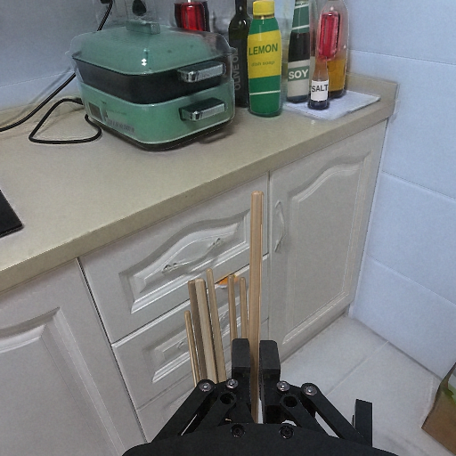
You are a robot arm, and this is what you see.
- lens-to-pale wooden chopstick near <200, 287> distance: 11 inches
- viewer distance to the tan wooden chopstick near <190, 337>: 11 inches
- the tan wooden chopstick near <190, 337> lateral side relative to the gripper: left
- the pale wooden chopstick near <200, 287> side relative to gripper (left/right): left
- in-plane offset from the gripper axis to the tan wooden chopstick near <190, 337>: 2 inches to the left, 2 inches down
